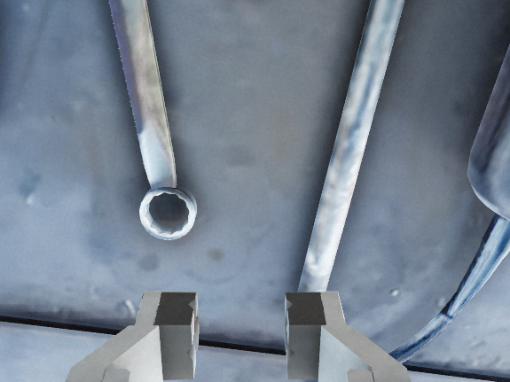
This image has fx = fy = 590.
(1) If the gripper were to line up with the long steel rod at <390, 7>, would it shift left or right?
A: right
B: left
Solution: A
(2) Distance the end effector must still advance to draw level with the long steel rod at <390, 7>?
A: 2.9 cm
B: 7.7 cm
C: 12.4 cm
D: 4.7 cm
Solution: B
(3) how far to strafe and how far to raise or lower to aim at pixel <502, 80>
A: right by 9.2 cm, up by 5.0 cm
B: right by 9.2 cm, down by 5.0 cm
C: left by 9.2 cm, down by 5.0 cm
D: left by 9.2 cm, up by 5.0 cm
Solution: A
(4) How far must I translate sideways so my jaws align with pixel <131, 292>?
A: left by 5.3 cm
B: right by 5.3 cm
Solution: A
